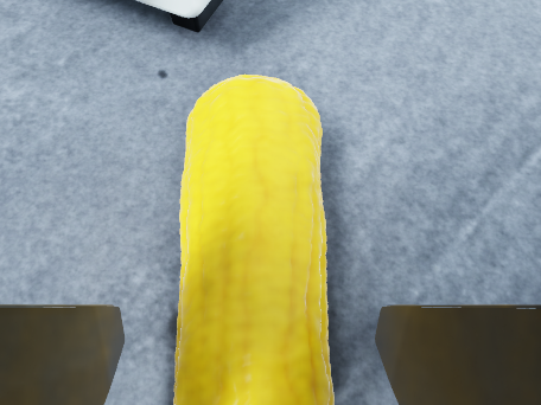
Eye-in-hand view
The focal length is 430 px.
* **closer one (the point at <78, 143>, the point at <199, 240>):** point at <199, 240>
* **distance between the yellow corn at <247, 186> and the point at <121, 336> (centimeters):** 4.9
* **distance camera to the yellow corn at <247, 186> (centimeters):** 10.6
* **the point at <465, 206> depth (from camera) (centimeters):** 15.3
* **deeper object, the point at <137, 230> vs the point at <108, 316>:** point at <137, 230>
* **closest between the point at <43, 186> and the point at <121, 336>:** point at <121, 336>
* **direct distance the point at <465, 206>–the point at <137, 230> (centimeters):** 11.3
